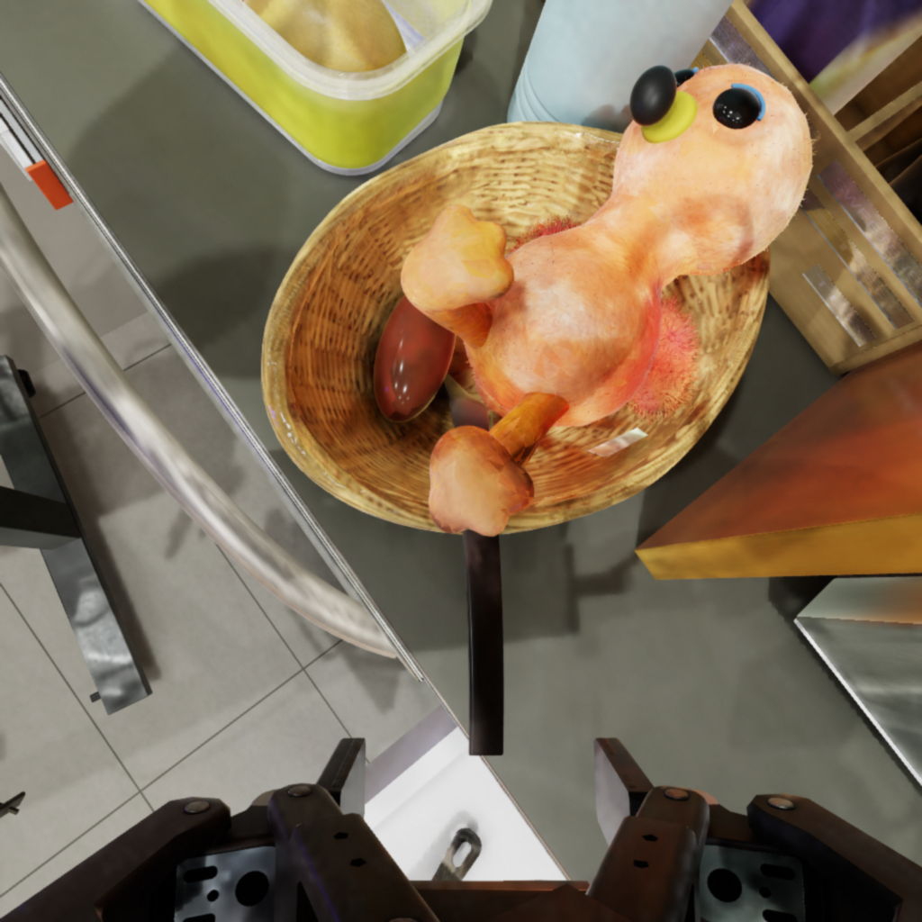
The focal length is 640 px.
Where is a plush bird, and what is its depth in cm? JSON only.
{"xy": [538, 338], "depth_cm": 21.9}
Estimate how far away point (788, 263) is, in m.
0.346
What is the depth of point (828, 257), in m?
0.325
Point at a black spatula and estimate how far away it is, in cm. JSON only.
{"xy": [492, 664], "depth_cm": 22.6}
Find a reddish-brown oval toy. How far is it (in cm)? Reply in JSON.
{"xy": [416, 363], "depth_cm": 28.2}
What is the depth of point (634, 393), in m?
0.255
